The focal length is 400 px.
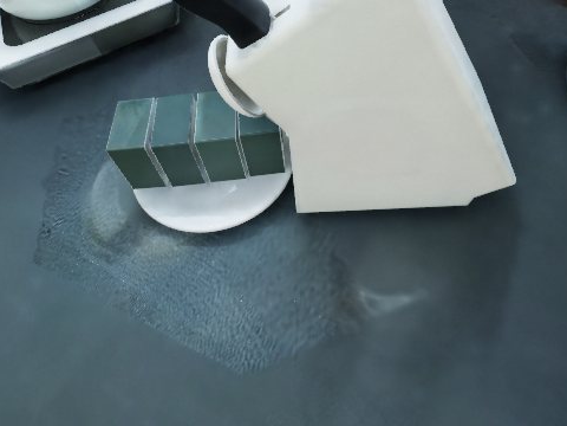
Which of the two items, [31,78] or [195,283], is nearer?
[195,283]

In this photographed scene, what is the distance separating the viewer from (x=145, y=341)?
0.643 ft

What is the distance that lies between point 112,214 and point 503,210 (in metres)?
0.22

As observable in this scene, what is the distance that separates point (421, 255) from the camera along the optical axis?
8.19 inches

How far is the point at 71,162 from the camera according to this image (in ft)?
0.86

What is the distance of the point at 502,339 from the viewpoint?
0.605 feet

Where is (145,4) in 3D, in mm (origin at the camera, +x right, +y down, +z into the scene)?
(-102, -154, 290)

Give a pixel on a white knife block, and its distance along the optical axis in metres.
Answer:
(399, 126), 0.162 metres

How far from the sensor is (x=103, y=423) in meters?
0.18

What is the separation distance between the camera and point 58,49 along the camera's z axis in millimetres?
278

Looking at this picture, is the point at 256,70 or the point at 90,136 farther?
the point at 90,136

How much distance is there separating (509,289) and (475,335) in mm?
30

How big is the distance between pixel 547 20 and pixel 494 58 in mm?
55

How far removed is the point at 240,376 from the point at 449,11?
11.58 inches

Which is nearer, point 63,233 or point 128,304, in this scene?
point 128,304

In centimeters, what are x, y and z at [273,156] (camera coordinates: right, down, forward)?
(-0.6, -3.0, 21.5)

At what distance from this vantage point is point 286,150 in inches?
9.35

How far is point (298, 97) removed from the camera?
149mm
